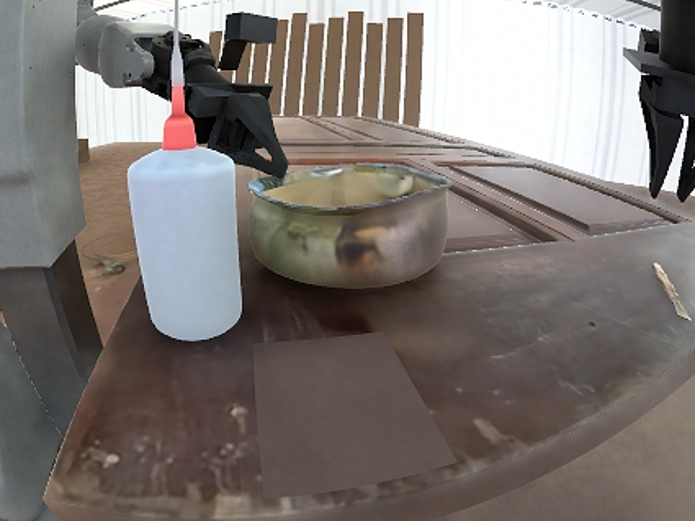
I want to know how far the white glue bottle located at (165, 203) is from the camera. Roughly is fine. 14 centimeters.
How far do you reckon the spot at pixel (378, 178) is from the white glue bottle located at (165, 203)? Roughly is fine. 23 centimeters.
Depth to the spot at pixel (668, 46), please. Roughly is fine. 14 centimeters.
